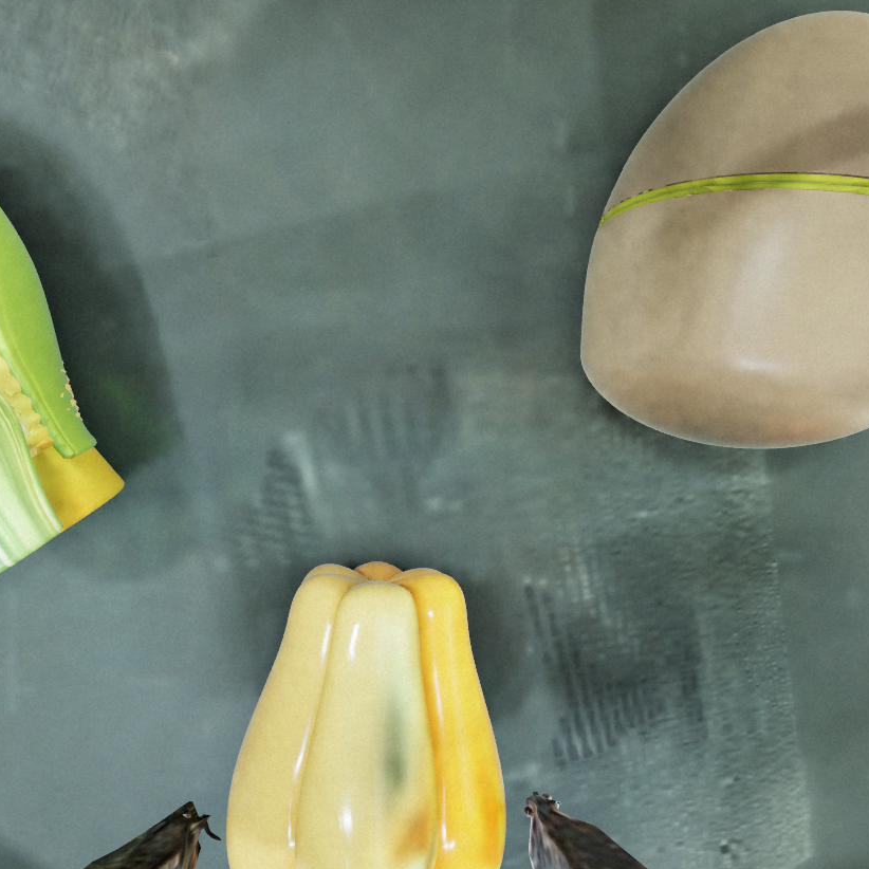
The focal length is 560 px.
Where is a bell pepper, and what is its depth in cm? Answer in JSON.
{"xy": [348, 773], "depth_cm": 8.3}
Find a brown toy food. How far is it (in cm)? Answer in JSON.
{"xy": [743, 270], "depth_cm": 6.7}
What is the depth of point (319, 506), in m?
0.12
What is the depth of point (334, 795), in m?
0.08
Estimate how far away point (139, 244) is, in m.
0.11
